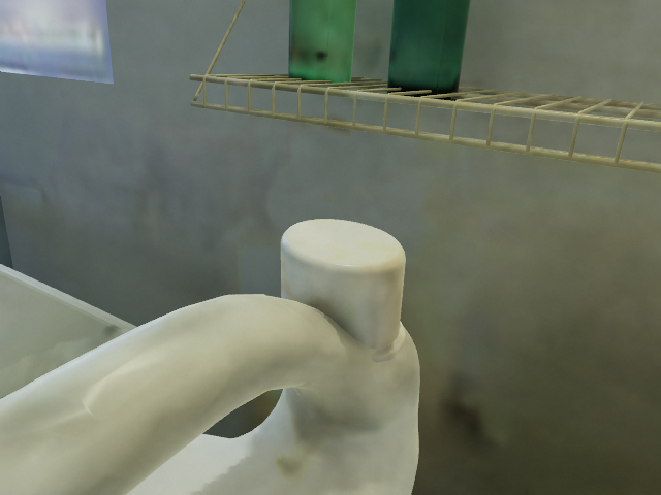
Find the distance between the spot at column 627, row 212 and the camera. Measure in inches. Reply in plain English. I'd estimate 19.2 inches.
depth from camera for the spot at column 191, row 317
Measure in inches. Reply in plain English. Estimated at 3.7 inches.
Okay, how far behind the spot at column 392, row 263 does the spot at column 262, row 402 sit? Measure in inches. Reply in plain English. It's 27.7 inches deeper.
